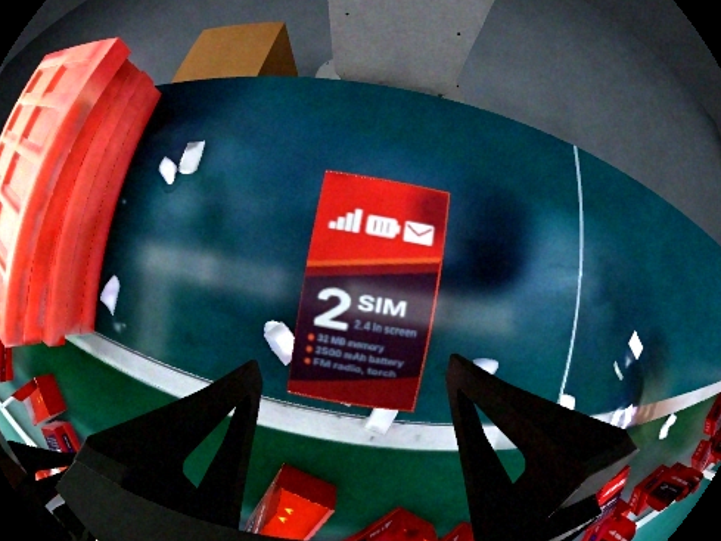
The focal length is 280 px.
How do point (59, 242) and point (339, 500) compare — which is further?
point (339, 500)

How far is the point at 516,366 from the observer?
1.052ft

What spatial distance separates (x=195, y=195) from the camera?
327 millimetres

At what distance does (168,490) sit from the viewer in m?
0.041

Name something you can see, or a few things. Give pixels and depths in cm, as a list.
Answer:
- shut red box (369, 248): 16.7 cm
- red tray (81, 269): 27.0 cm

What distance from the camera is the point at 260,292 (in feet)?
1.052

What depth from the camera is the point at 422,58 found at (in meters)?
0.301

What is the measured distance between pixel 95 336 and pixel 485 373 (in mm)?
528

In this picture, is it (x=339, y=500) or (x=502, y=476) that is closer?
(x=502, y=476)

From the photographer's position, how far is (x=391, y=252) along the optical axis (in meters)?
0.167

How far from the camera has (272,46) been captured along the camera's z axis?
2.192 ft

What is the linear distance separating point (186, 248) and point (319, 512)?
0.389 metres

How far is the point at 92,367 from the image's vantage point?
0.313 meters

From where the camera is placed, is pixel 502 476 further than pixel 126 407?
No

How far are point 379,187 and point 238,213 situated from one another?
0.228 metres

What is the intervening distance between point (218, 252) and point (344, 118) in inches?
9.32

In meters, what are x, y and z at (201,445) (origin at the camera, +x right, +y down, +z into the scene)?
(-0.231, 0.256, 0.312)

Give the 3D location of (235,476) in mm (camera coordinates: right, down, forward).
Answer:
(-44, 72, 74)
